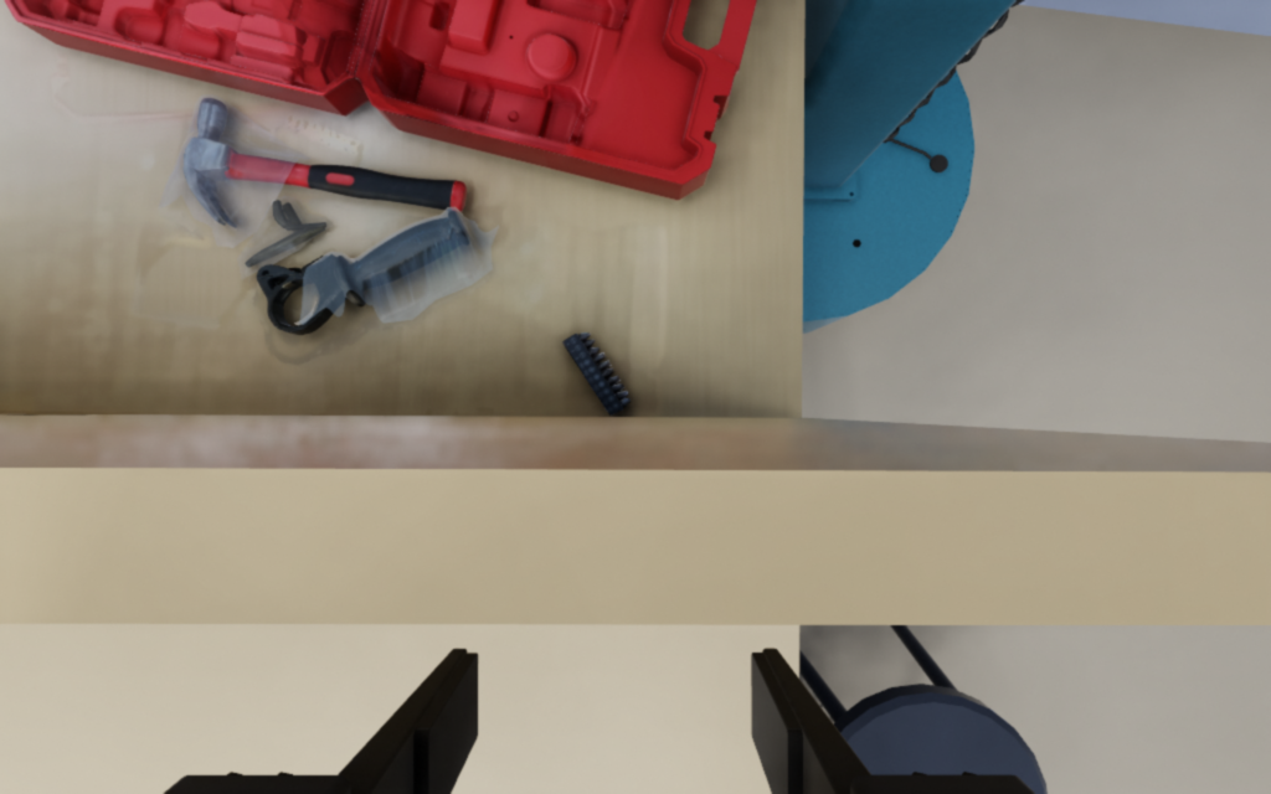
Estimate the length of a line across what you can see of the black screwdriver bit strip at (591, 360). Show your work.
Actual span: about 7.2 cm
Edge pixels: (574, 335), (623, 408)
Span in pixels = sqrt((623 - 574)^2 + (408 - 335)^2) = 88 px
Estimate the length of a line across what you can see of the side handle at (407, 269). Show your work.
Actual span: about 18.7 cm
Edge pixels: (268, 314), (492, 243)
Span in pixels = sqrt((492 - 268)^2 + (314 - 243)^2) = 235 px
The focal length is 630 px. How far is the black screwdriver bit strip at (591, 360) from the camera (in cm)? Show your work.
Depth = focal length * actual span / span in pixels = 630 * 7.2 / 88 = 51.5 cm
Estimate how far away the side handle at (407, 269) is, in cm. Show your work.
Depth = focal length * actual span / span in pixels = 630 * 18.7 / 235 = 50.1 cm
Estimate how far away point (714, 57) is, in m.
0.482
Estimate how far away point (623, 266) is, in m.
0.529
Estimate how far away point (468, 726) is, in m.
0.158
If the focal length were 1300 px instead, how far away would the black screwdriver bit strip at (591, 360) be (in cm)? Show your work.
Depth = focal length * actual span / span in pixels = 1300 * 7.2 / 88 = 106.4 cm
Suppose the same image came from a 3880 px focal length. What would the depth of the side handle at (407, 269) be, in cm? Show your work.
Depth = focal length * actual span / span in pixels = 3880 * 18.7 / 235 = 308.7 cm
